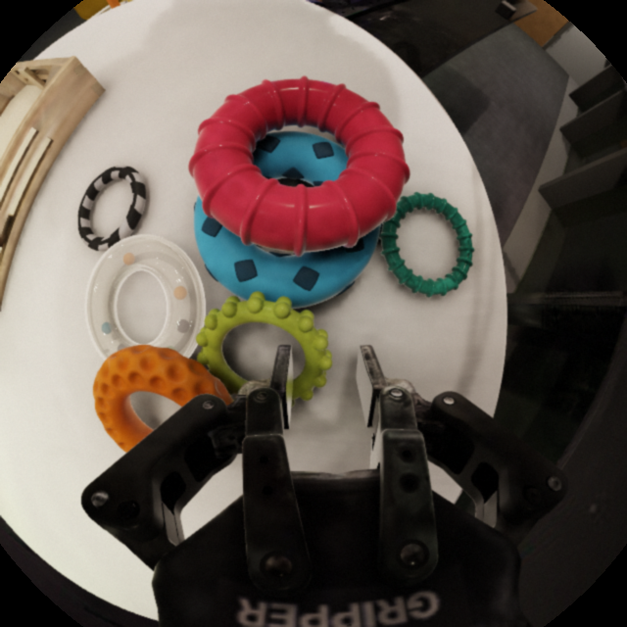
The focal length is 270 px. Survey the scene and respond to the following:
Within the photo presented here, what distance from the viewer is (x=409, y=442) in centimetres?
6.2

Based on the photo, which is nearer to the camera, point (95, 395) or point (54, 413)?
point (95, 395)

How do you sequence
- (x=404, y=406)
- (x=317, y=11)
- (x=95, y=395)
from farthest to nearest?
1. (x=317, y=11)
2. (x=95, y=395)
3. (x=404, y=406)

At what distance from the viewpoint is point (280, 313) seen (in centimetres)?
11.0

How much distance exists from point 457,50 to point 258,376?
1.765ft

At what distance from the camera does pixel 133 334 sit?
5.59 inches

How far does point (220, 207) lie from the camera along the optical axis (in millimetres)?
87

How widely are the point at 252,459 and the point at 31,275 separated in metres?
0.241

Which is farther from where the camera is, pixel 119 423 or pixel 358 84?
pixel 358 84

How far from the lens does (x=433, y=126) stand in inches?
5.76

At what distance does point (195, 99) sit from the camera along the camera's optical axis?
135mm

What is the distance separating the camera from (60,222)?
0.133 metres

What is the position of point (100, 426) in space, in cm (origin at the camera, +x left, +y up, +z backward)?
(15.9, -8.4, -14.3)

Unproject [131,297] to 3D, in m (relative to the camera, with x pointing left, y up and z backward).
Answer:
(0.113, 0.010, -0.141)

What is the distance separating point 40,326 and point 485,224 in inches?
13.64

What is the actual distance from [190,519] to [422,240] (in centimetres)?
26.3

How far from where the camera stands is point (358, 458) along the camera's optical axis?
0.155m

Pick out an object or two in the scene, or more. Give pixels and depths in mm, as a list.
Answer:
- light green ring [214, 332]: 117 mm
- clear ring [190, 286]: 125 mm
- red ring [345, 116]: 95 mm
- dark green ring [461, 266]: 142 mm
